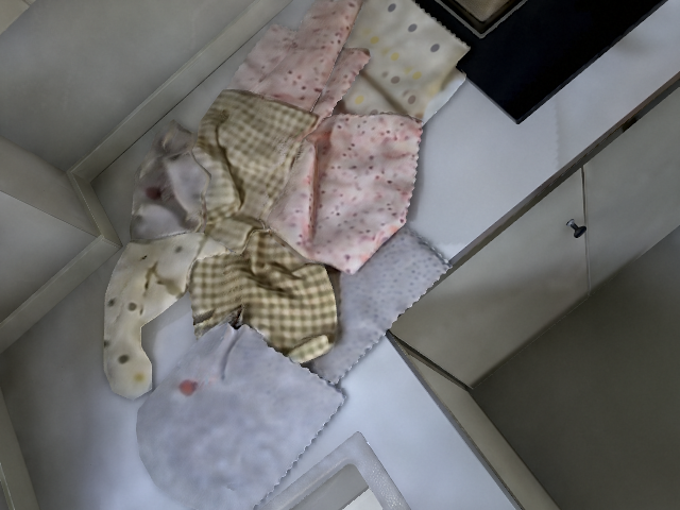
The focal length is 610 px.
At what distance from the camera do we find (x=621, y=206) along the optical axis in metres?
1.062

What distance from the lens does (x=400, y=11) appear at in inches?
36.42

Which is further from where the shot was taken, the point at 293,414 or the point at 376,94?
the point at 376,94

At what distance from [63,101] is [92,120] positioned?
0.203 ft

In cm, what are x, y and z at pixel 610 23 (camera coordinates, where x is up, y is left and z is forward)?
(30.3, -35.4, 79.5)

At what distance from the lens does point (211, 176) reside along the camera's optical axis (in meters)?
0.931

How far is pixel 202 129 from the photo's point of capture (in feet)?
3.199

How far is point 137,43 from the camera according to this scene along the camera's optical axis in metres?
0.952

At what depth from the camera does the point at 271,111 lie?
0.938 meters

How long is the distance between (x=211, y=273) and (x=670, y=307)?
3.834ft

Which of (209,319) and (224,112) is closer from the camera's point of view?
(209,319)

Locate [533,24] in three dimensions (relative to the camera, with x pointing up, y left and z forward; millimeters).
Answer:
(317, -267, 837)

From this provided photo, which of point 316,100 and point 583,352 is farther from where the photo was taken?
point 583,352

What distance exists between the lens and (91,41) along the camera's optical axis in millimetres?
910

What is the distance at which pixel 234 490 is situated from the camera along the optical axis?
778 mm

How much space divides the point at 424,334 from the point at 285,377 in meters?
0.280

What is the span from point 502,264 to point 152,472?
1.948ft
